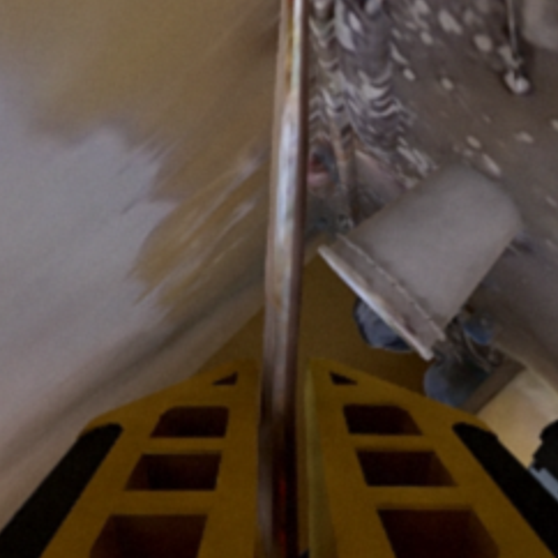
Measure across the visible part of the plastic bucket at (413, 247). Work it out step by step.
Actual size ≈ 19.8 cm
Edge pixels: (371, 306), (495, 182)
Size in the image = √((495 - 371)² + (306 - 182)²) = 175 px
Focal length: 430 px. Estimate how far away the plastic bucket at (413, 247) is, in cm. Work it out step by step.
Depth = focal length · actual size / size in the image = 430 · 19.8 / 175 = 48.7 cm
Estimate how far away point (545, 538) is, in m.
0.043
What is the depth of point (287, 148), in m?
0.056
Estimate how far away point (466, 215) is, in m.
0.465
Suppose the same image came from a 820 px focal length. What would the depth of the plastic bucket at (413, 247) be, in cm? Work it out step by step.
Depth = focal length · actual size / size in the image = 820 · 19.8 / 175 = 92.8 cm
